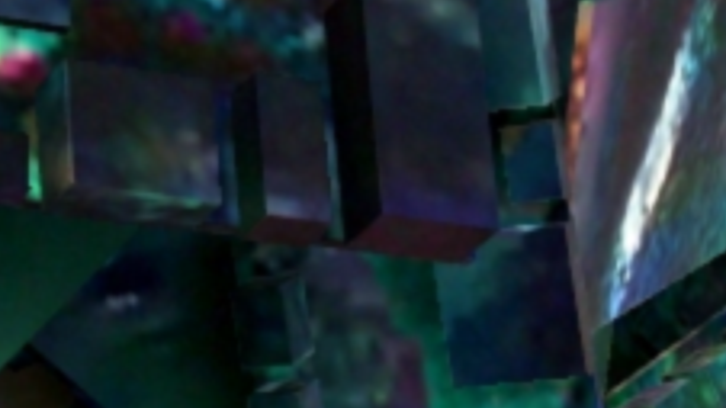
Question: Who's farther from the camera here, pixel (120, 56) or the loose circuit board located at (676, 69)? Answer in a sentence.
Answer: Out of pixel (120, 56) and the loose circuit board located at (676, 69), the one further from the camera is the loose circuit board located at (676, 69).

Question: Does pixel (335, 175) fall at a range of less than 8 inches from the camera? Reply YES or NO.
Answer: NO

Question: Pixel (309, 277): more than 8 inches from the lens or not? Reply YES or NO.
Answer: YES

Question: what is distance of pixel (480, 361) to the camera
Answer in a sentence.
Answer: From the viewpoint of this photo, pixel (480, 361) is 14.2 inches away.

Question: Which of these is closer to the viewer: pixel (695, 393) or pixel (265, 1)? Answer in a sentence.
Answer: Of pixel (695, 393) and pixel (265, 1), the lower depth value goes to pixel (265, 1).

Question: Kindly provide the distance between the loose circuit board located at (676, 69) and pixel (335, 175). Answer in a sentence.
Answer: The loose circuit board located at (676, 69) and pixel (335, 175) are 2.2 inches apart.

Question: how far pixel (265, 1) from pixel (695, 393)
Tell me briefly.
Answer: Between pixel (265, 1) and pixel (695, 393), the distance is 3.4 inches.

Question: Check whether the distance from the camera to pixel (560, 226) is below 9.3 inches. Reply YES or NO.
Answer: NO

